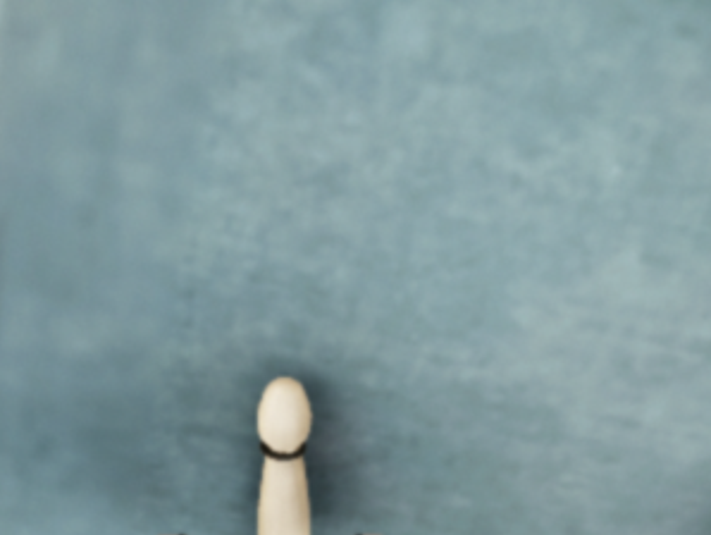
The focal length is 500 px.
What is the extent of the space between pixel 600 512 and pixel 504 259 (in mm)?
87

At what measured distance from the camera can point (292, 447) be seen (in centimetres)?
12.6

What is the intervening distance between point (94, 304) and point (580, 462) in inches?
5.70

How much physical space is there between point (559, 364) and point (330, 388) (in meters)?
0.063

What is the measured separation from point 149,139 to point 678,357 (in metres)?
0.152

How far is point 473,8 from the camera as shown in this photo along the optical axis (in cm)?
12.0

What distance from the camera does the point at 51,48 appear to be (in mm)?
106

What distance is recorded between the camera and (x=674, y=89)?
13.2cm

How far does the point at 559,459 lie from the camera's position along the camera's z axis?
15.3 cm

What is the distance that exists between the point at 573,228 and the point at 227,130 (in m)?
0.091

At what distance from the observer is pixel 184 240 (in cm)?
12.1

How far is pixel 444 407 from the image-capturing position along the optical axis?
14.3cm

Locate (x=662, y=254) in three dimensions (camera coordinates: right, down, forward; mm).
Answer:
(77, -3, 142)

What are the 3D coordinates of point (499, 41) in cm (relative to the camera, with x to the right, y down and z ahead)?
(3.2, -5.2, 12.2)

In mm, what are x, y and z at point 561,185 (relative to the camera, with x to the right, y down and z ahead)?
(50, -20, 133)

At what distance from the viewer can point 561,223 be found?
0.135 metres

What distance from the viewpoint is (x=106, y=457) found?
5.18 inches
